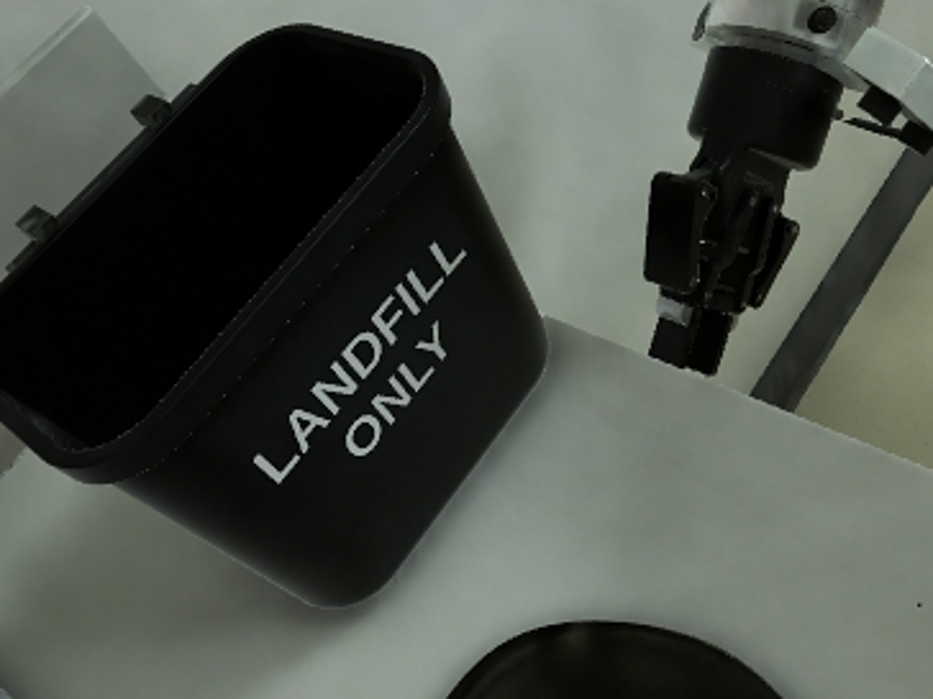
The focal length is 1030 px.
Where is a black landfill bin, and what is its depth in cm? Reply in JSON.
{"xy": [283, 418], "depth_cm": 35.9}
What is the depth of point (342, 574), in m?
0.417
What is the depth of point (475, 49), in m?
0.765
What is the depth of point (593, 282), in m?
0.977
